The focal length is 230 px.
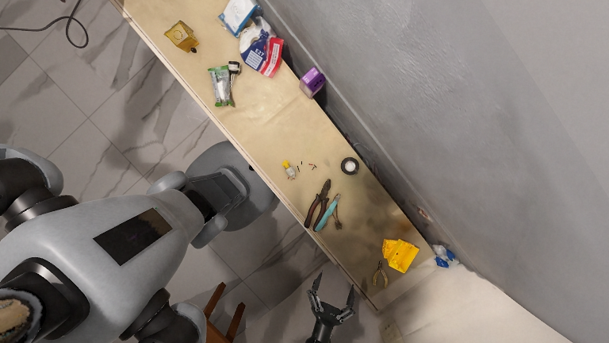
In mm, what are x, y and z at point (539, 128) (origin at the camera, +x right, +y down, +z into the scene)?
(250, -46, 243)

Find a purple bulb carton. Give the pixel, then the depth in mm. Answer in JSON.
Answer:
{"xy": [314, 84], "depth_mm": 716}

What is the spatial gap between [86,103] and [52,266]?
1.853m

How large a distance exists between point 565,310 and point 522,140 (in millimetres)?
445

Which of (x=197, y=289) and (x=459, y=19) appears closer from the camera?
(x=459, y=19)

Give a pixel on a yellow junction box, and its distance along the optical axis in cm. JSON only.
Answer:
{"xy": [403, 256], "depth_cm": 87.0}

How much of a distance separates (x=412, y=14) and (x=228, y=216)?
144.8 centimetres

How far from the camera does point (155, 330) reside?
0.452 m

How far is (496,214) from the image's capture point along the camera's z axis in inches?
17.06

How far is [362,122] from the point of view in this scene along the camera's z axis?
73.5cm

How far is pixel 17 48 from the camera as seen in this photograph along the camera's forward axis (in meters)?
1.603

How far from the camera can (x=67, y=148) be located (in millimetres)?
1704

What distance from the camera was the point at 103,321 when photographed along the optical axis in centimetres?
39.2

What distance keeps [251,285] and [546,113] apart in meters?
2.021

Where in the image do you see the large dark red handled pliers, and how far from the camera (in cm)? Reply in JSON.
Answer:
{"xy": [319, 196], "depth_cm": 87.5}

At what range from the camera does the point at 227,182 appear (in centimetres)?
131.2

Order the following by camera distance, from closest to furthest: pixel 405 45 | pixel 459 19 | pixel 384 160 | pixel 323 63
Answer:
1. pixel 459 19
2. pixel 405 45
3. pixel 323 63
4. pixel 384 160

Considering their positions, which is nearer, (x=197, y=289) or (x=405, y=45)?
(x=405, y=45)

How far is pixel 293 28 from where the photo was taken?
0.670 meters

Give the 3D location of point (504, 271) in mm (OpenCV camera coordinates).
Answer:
(507, 254, 579)
